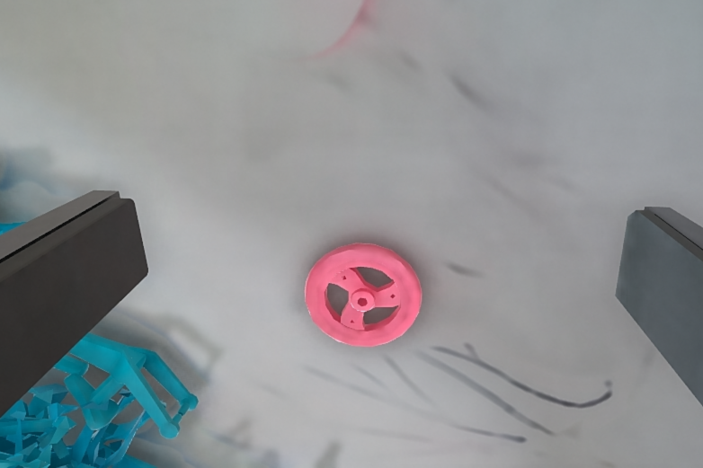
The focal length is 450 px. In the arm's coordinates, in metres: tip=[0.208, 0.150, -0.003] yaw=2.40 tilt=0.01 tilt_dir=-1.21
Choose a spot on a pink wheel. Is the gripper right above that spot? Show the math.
Pink wheel: at (349, 332)
Where the gripper would land: (389, 178)
Error right in the picture ~ -0.010 m
Error up in the picture ~ -0.043 m
Picture right, in the arm's axes = (cos(yaw), sin(yaw)) = (cos(2.40), sin(2.40)) = (-0.737, 0.675)
Picture up, in the arm's axes = (-sin(yaw), cos(yaw)) = (-0.675, -0.737)
Move = error right * picture right + error up * picture up = -0.010 * (-0.737, 0.675) + (-0.043) * (-0.675, -0.737) = (0.036, 0.025) m
Goal = tip + move = (0.208, 0.150) + (0.036, 0.025) = (0.244, 0.175) m
Distance to move = sqrt(0.036**2 + 0.025**2) = 0.044 m
Lined up (within 0.02 m)? 0.044 >= 0.02, so no
